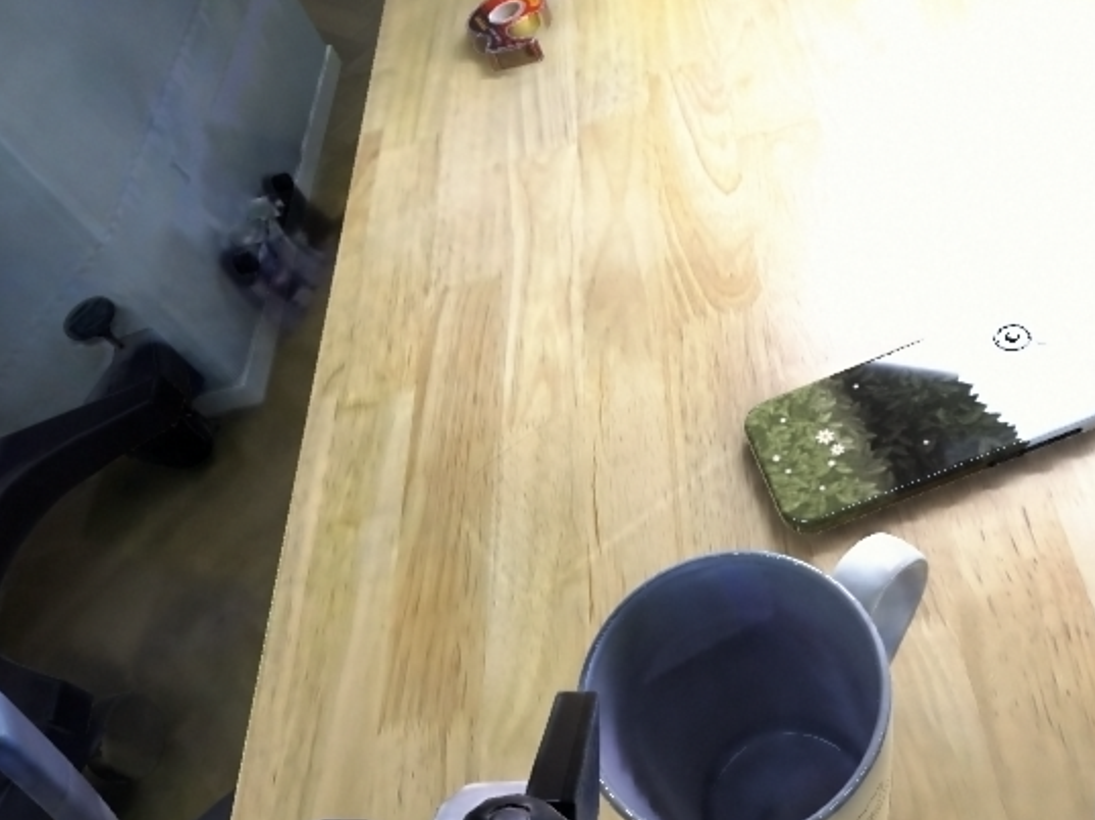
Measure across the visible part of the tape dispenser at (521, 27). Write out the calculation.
Actual span ≈ 6.3 cm
Edges: (473, 43), (552, 17)
Span in the image = √((552 - 473)² + (43 - 17)²) = 83 px
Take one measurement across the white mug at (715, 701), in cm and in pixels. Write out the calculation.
Actual span ≈ 8.5 cm
Edges: (579, 679), (893, 731)
Span in the image = √((893 - 579)² + (731 - 679)²) = 318 px
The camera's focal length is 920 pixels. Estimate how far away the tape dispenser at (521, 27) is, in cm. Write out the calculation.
Depth = focal length × actual span / span in the image = 920 × 6.3 / 83 = 69.8 cm
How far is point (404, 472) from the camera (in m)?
0.493
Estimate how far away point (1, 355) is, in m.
1.525
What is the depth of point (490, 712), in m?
0.402
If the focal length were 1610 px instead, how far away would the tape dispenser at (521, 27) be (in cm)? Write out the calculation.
Depth = focal length × actual span / span in the image = 1610 × 6.3 / 83 = 122.2 cm
